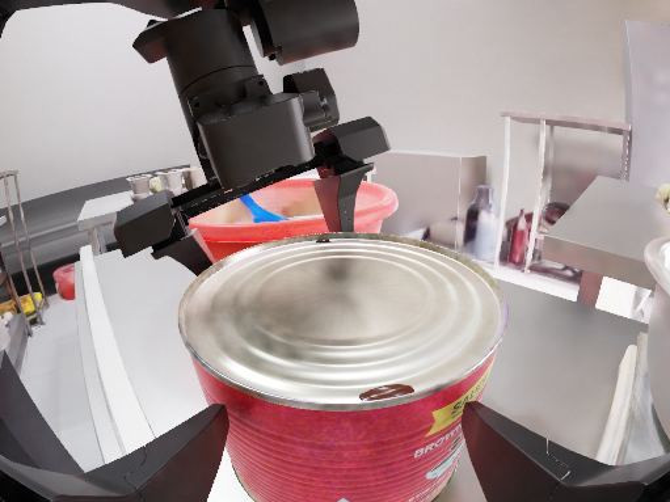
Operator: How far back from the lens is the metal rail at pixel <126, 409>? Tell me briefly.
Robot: From the viewpoint of this photo, the metal rail at pixel <126, 409> is 8.6 inches away.
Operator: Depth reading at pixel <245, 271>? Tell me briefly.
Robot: Along the camera's viewing axis, pixel <245, 271> is 7.0 inches out.
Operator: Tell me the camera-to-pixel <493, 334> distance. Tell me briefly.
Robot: Measured from the camera, pixel <493, 334> is 4.6 inches away.
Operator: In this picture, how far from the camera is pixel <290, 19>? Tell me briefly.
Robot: In this image, the depth of pixel <290, 19> is roughly 6.6 inches.
